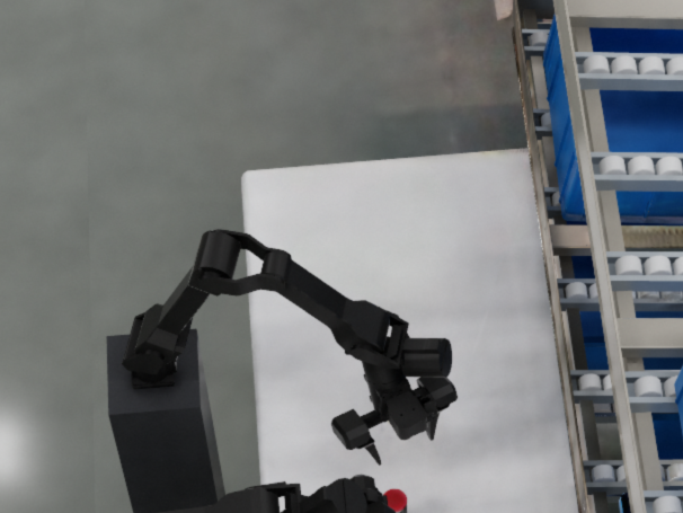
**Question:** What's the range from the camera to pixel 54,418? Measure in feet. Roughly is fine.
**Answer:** 15 feet

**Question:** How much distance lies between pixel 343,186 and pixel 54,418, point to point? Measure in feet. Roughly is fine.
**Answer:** 3 feet

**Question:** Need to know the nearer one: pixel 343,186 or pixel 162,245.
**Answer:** pixel 343,186

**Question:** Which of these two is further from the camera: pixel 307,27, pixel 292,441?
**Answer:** pixel 307,27

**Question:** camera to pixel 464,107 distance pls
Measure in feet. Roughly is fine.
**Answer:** 16 feet

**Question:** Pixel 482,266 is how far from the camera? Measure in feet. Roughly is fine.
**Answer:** 12 feet

